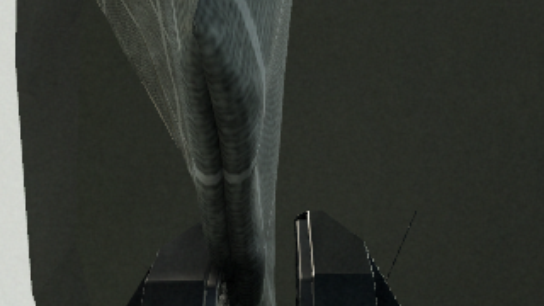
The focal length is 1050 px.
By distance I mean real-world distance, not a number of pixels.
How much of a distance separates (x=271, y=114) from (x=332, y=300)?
0.082ft

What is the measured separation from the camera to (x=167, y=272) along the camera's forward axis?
0.373 feet

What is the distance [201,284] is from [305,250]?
1.7 centimetres

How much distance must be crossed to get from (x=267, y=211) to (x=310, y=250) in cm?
1.3

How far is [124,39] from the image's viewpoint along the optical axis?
0.670ft

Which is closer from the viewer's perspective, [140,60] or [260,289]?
[260,289]

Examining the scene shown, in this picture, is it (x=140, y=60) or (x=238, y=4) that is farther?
(x=140, y=60)

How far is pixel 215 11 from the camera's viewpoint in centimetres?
8.1

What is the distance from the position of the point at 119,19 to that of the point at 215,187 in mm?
106

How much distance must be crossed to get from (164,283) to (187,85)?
1.22 inches

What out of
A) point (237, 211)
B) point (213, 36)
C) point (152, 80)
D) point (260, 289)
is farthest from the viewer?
point (152, 80)

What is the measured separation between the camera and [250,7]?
0.090m

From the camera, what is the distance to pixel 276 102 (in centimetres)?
12.5

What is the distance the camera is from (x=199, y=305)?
10.7cm

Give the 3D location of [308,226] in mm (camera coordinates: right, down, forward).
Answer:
(5, 9, 131)

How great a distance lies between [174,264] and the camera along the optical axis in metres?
0.117

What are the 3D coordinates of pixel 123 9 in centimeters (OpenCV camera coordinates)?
(-2.8, -2.7, 19.5)

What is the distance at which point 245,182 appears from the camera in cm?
10.3

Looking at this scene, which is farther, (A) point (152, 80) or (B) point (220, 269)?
(A) point (152, 80)

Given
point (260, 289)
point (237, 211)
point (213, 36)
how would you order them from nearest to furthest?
point (213, 36) < point (237, 211) < point (260, 289)

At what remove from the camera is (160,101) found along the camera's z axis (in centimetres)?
20.0

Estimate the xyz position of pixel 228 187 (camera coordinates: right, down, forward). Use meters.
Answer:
(-0.004, 0.003, 0.103)
